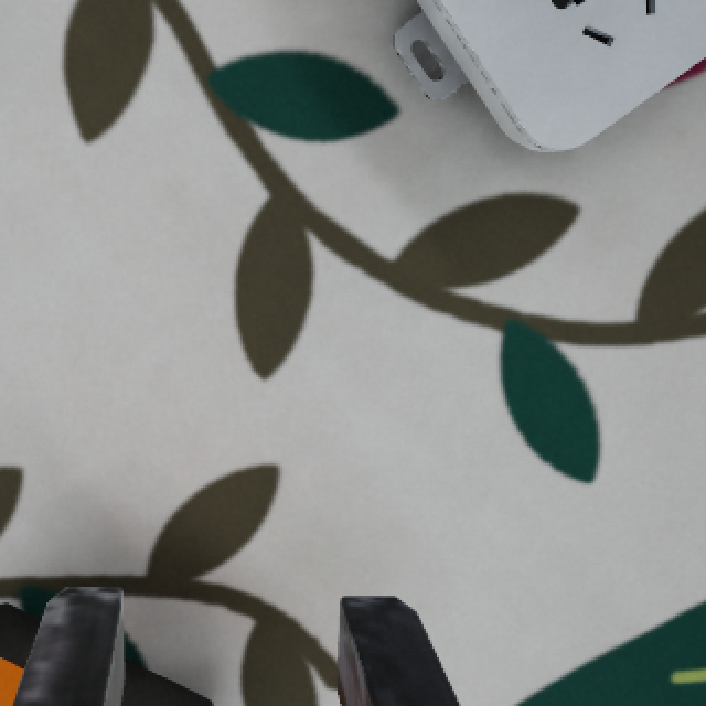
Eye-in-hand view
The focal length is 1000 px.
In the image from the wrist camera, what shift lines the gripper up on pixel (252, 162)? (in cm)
Right by 0.7 centimeters and up by 7.2 centimeters.
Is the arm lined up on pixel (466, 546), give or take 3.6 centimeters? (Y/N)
N.
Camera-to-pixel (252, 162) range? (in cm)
Approximately 25.9 centimeters.
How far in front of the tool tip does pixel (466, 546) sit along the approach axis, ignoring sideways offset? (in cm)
Approximately 12.4 centimeters.
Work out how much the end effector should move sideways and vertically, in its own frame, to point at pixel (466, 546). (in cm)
Right by 6.9 centimeters and down by 3.4 centimeters.
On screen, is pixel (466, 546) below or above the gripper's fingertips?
Above.
